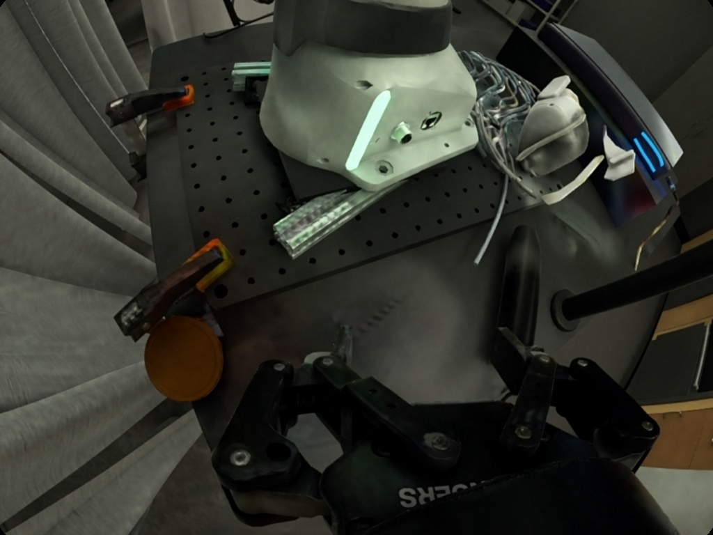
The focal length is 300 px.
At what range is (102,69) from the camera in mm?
682

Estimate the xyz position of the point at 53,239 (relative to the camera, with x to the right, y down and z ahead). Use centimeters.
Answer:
(-65.2, -5.9, 42.0)

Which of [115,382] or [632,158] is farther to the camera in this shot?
[115,382]

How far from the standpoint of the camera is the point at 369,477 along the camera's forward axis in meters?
0.063

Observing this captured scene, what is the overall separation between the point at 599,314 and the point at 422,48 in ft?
6.448

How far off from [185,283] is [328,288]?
11.7 cm

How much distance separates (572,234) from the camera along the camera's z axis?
344 mm

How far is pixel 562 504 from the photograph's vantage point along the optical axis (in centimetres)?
2.6

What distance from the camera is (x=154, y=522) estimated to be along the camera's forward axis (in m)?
0.669

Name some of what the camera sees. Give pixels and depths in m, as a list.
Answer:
- black cylinder (517, 308): 0.246 m
- laptop (571, 44): 0.335 m
- round orange lid (177, 340): 0.204 m
- white headset (547, 145): 0.306 m

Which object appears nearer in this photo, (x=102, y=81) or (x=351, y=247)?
(x=351, y=247)

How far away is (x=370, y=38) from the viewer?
0.137 m

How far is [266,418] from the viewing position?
0.260ft

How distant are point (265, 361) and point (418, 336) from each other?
172 millimetres

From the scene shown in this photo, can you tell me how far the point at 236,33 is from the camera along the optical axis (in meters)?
0.350

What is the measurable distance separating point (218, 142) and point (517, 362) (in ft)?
0.987

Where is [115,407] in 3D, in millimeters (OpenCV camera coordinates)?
(-394, 229, 351)

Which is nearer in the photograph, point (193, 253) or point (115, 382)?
point (193, 253)
